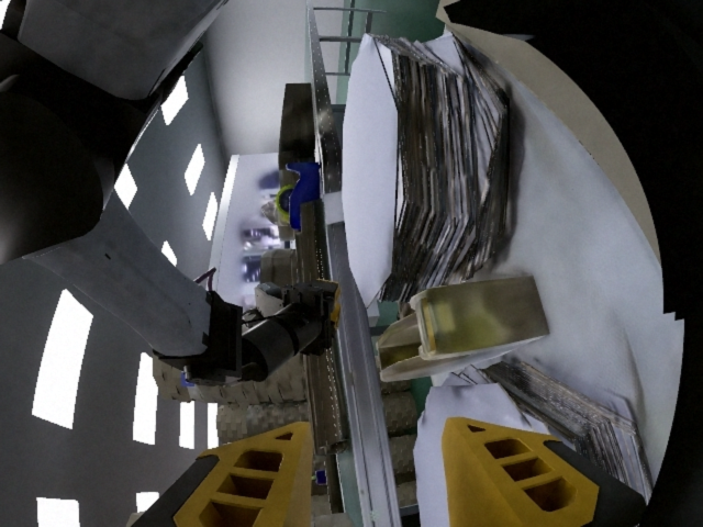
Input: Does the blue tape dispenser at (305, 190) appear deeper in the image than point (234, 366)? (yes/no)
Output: yes
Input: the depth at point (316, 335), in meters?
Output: 0.390 meters
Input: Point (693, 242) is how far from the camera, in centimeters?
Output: 0.9 centimeters
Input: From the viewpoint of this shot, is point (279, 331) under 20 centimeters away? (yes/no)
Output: no
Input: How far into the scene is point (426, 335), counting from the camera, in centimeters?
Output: 22.5 centimeters
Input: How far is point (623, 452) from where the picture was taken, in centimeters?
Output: 12.4 centimeters
